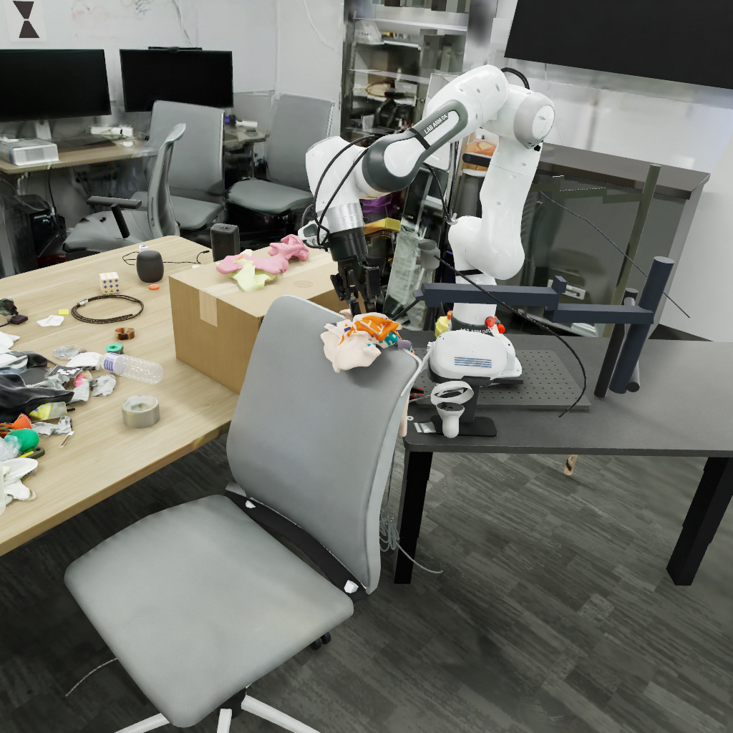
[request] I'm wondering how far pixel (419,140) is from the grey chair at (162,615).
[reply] 1.05 meters
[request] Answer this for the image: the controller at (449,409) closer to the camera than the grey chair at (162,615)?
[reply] Nope
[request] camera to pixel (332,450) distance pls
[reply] 1.39 meters
